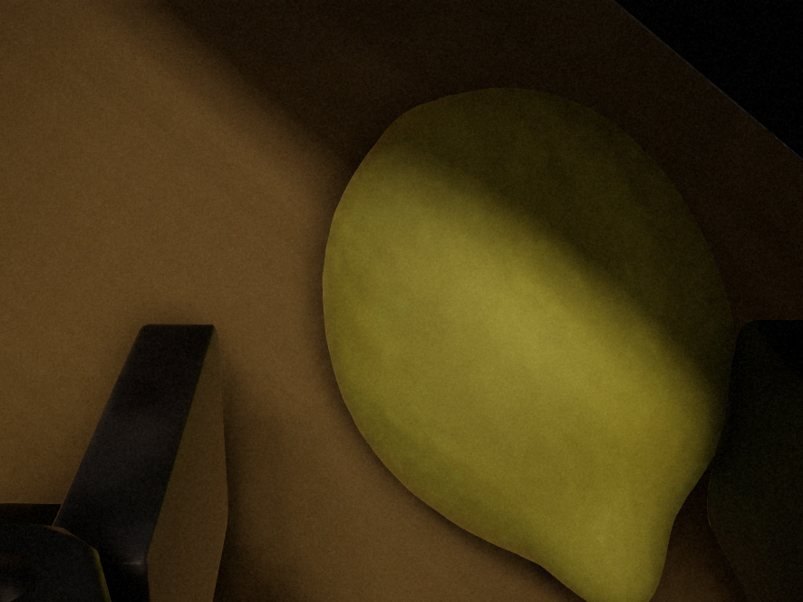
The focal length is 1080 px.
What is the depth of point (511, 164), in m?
0.10
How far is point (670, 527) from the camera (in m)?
0.10
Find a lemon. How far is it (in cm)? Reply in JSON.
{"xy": [574, 388], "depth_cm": 9.1}
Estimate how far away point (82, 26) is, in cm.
13.9
